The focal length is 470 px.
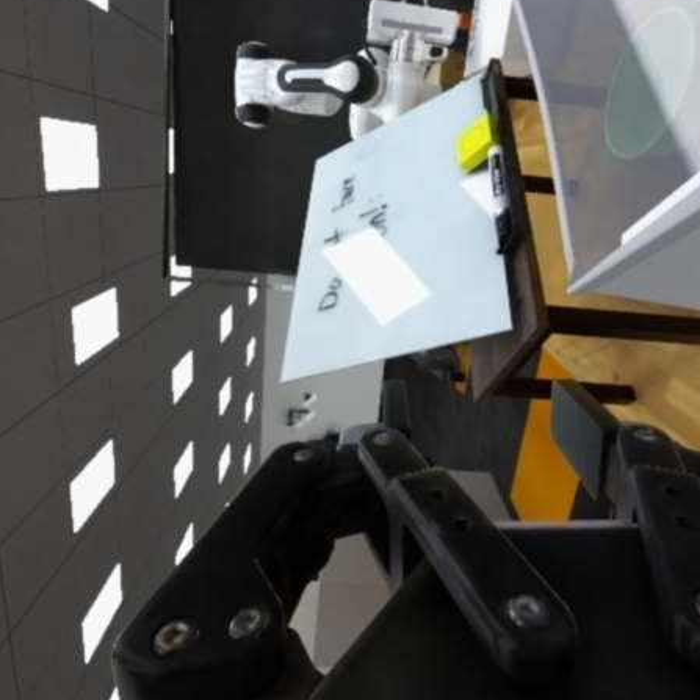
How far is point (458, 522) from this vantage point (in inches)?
3.29

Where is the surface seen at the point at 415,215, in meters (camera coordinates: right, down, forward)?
(0.084, -0.171, 0.573)

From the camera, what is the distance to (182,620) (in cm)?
7.4

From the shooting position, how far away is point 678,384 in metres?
0.497

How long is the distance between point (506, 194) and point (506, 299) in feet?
0.373

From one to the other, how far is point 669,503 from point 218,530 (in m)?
0.081

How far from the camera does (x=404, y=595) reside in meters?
0.079

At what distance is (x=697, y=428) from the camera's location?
470 mm

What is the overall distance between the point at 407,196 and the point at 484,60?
56.6cm

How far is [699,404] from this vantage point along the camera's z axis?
468 mm

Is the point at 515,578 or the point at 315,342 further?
the point at 315,342

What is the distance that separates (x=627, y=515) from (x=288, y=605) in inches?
2.84

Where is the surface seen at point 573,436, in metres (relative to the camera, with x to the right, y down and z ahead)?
(0.068, 0.025, 0.142)

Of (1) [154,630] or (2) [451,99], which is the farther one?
(2) [451,99]

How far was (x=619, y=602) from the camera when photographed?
0.075 metres

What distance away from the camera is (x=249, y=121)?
50.25 inches

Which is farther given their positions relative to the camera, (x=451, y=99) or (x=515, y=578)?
(x=451, y=99)
